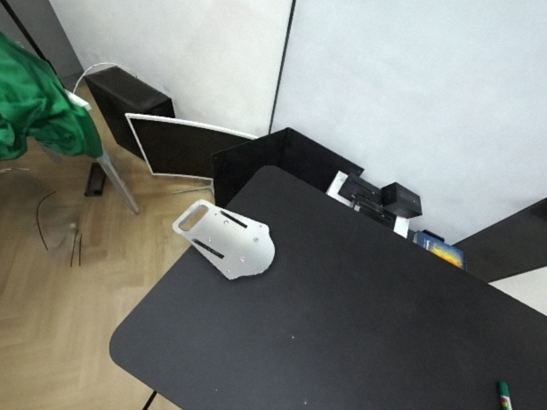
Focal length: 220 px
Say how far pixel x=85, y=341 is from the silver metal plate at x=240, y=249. Approximately 1.028 meters
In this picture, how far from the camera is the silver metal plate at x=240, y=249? Approximately 0.605 meters
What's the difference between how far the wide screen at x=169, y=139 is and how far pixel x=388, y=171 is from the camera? Approximately 0.247 meters
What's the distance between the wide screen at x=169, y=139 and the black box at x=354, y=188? Approximately 1.045 meters
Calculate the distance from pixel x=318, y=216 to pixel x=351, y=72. Approximately 0.609 meters
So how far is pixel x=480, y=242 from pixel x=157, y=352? Approximately 1.409 meters
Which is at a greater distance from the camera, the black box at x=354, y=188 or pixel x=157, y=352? The black box at x=354, y=188
